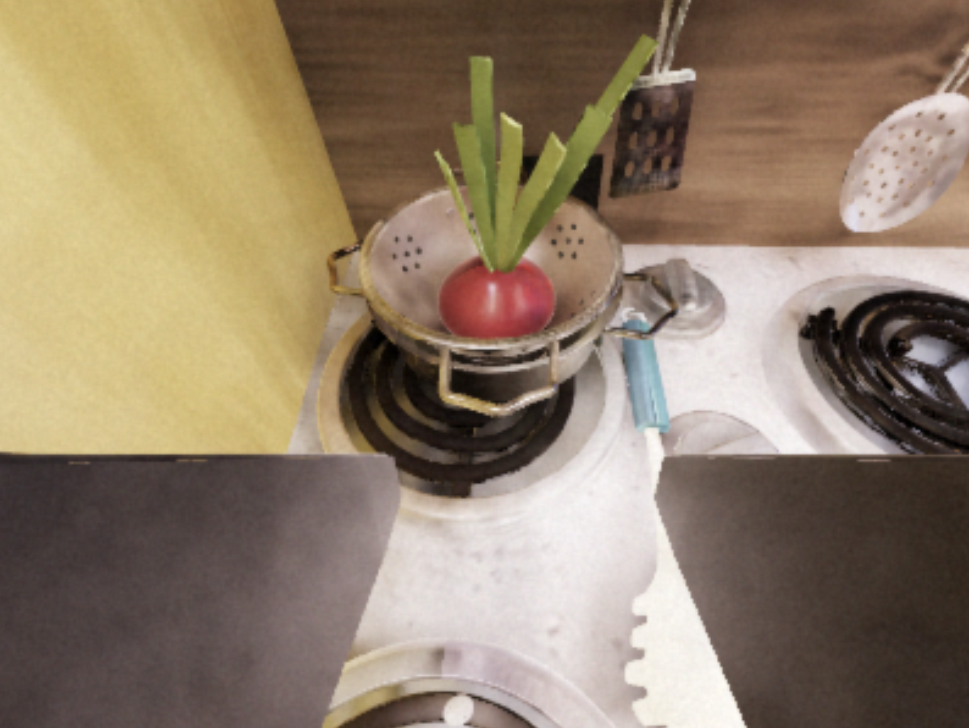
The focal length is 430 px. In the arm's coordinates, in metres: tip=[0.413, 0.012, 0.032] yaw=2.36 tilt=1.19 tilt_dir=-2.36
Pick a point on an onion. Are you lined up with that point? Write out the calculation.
Onion: at (496, 287)
Where the gripper would land if lowered vertically: (522, 566)
Offset right in the picture: about -0.010 m
Offset up in the picture: about 0.088 m
Picture right, in the arm's axes = (cos(yaw), sin(yaw)) = (cos(2.36), sin(2.36)) = (-0.710, 0.704)
Picture up, in the arm's axes = (-sin(yaw), cos(yaw)) = (-0.704, -0.710)
Move = offset right * picture right + offset up * picture up = -0.010 * (-0.710, 0.704) + 0.088 * (-0.704, -0.710) = (-0.055, -0.070) m
Target = tip + move = (0.413, 0.012) + (-0.055, -0.070) = (0.358, -0.058) m
Distance to move = sqrt((-0.055)^2 + (-0.070)^2) = 0.089 m
Lined up (within 0.02 m)? 0.089 >= 0.02, so no
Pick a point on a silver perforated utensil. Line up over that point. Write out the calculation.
Silver perforated utensil: at (933, 169)
Where the gripper would land if lowered vertically: (522, 566)
Offset right in the picture: about 0.157 m
Offset up in the picture: about 0.125 m
Picture right, in the arm's axes = (cos(yaw), sin(yaw)) = (cos(2.36), sin(2.36)) = (-0.710, 0.704)
Picture up, in the arm's axes = (-sin(yaw), cos(yaw)) = (-0.704, -0.710)
Move = offset right * picture right + offset up * picture up = 0.157 * (-0.710, 0.704) + 0.125 * (-0.704, -0.710) = (-0.199, 0.022) m
Target = tip + move = (0.413, 0.012) + (-0.199, 0.022) = (0.214, 0.034) m
Distance to move = sqrt((-0.199)^2 + 0.022^2) = 0.200 m
Lined up before the move (within 0.02 m)? 0.200 >= 0.02, so no
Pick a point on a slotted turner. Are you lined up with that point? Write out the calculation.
Slotted turner: at (670, 89)
Where the gripper would land if lowered vertically: (522, 566)
Offset right in the picture: about 0.054 m
Offset up in the picture: about 0.142 m
Picture right, in the arm's axes = (cos(yaw), sin(yaw)) = (cos(2.36), sin(2.36)) = (-0.710, 0.704)
Picture up, in the arm's axes = (-sin(yaw), cos(yaw)) = (-0.704, -0.710)
Move = offset right * picture right + offset up * picture up = 0.054 * (-0.710, 0.704) + 0.142 * (-0.704, -0.710) = (-0.138, -0.063) m
Target = tip + move = (0.413, 0.012) + (-0.138, -0.063) = (0.275, -0.051) m
Distance to move = sqrt((-0.138)^2 + (-0.063)^2) = 0.152 m
Lined up (within 0.02 m)? 0.152 >= 0.02, so no
